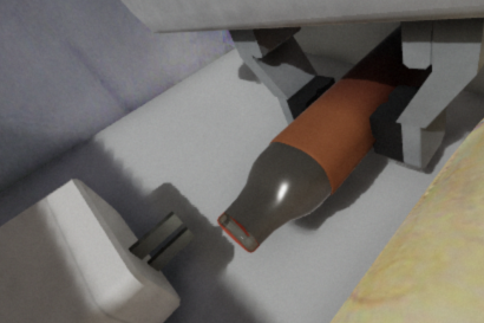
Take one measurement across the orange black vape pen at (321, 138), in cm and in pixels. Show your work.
Real size ≈ 2.3 cm
Edge pixels: (300, 114), (351, 171)
Size in pixels = √((351 − 300)² + (171 − 114)²) = 76 px
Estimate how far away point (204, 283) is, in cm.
9.2
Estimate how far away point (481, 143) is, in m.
0.062
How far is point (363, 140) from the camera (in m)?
0.079
